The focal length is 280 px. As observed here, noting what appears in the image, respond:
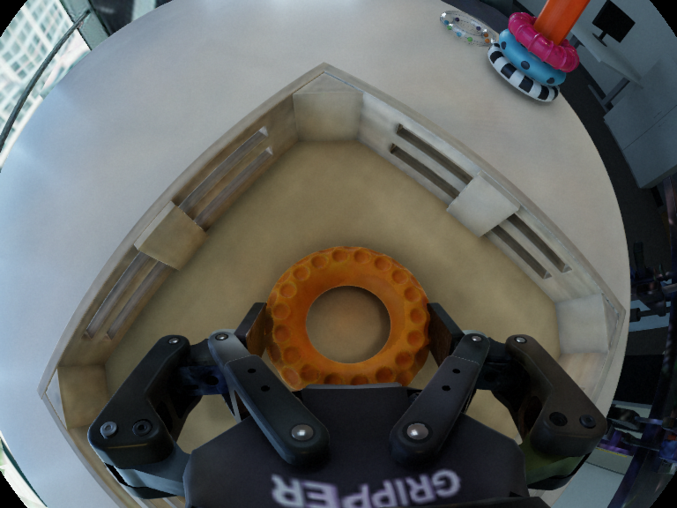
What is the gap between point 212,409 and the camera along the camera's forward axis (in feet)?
0.465

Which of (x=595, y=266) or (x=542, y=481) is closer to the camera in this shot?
(x=542, y=481)

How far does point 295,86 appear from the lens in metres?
0.150

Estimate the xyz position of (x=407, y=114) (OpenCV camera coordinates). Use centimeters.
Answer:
(4.1, -8.3, 14.6)

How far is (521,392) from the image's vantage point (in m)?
0.087

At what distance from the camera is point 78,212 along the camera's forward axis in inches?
7.01

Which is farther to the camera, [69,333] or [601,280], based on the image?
[601,280]

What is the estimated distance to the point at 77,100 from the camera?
22.4cm

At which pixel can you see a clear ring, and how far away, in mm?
(456,24), 247 mm

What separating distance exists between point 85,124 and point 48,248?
6.18 inches

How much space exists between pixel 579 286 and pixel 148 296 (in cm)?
29.2

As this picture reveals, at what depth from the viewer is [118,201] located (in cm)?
18.2

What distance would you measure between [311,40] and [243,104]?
12.3cm

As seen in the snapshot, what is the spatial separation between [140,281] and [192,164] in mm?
79

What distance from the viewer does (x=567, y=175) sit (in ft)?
0.693

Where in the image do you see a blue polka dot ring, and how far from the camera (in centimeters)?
(522, 53), 19.8 centimeters

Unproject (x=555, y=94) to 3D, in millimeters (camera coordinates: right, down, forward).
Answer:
(262, -192, 221)

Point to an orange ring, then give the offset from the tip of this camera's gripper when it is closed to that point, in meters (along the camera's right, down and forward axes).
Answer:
[412,318], offset (0.031, -0.002, -0.023)

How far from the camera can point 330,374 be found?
11.5 centimetres

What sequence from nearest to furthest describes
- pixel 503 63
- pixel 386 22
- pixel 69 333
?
1. pixel 69 333
2. pixel 503 63
3. pixel 386 22
